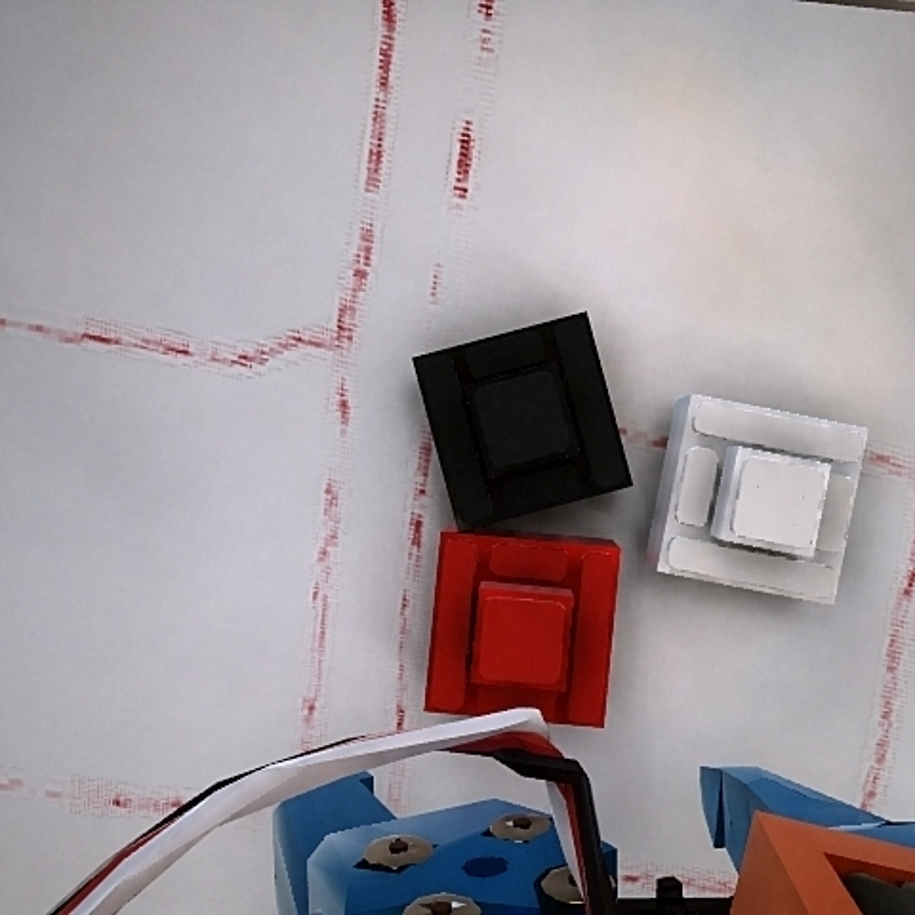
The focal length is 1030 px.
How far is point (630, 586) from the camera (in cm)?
20.0
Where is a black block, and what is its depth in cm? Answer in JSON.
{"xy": [490, 395], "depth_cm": 16.9}
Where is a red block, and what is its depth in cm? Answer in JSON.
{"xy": [549, 622], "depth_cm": 16.9}
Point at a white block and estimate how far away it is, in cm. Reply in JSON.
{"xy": [736, 506], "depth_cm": 16.9}
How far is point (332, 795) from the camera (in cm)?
12.7
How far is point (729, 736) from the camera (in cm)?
20.0
